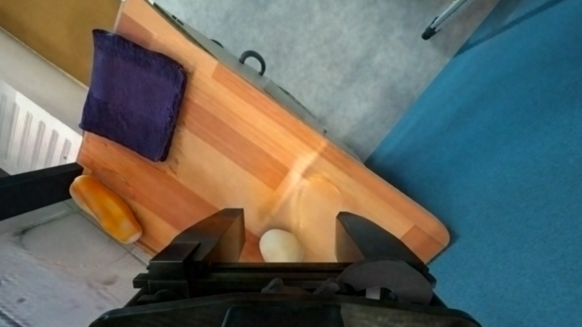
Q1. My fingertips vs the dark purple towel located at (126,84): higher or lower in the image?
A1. lower

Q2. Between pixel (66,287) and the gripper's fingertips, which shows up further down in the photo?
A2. pixel (66,287)

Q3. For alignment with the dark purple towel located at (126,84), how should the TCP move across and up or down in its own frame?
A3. left: 0.167 metres / up: 0.105 metres

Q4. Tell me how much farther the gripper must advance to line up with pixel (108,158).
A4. roughly 0.154 metres

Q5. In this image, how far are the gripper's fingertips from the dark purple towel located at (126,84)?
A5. roughly 0.237 metres

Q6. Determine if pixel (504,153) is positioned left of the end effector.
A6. no

